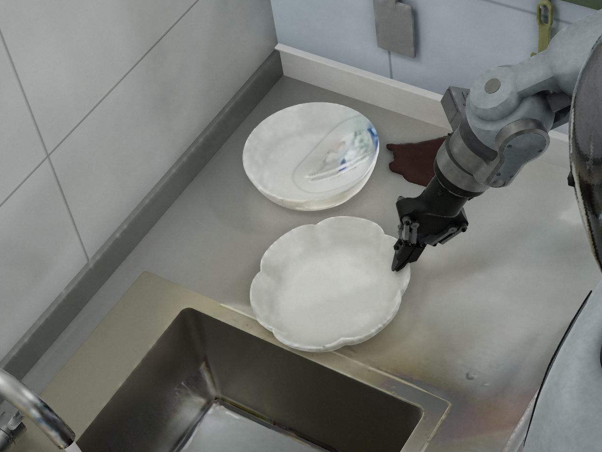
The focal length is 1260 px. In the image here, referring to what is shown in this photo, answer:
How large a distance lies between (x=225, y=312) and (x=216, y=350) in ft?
0.27

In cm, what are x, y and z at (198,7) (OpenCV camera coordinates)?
(-13.8, -29.3, 169.6)

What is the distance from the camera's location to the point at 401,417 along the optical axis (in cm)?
155.5

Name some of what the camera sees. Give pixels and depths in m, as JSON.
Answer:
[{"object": "spatula", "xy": [391, 38], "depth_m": 1.745}]

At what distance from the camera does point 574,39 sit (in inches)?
52.41

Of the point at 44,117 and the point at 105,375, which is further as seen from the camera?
the point at 105,375

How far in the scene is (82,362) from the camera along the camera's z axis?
162.2cm

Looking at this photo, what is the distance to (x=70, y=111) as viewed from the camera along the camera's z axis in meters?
1.53

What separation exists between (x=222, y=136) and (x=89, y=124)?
30.8 centimetres

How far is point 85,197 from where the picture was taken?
162.0 cm

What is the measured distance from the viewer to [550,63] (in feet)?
4.39

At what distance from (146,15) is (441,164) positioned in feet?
1.43

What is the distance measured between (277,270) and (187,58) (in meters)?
0.32

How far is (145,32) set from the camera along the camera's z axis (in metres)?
1.61

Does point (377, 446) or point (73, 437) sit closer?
point (73, 437)

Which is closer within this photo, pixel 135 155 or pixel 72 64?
pixel 72 64

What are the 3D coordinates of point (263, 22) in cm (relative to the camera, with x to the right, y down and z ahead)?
(-5.5, -29.8, 185.7)

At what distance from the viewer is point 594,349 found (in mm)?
879
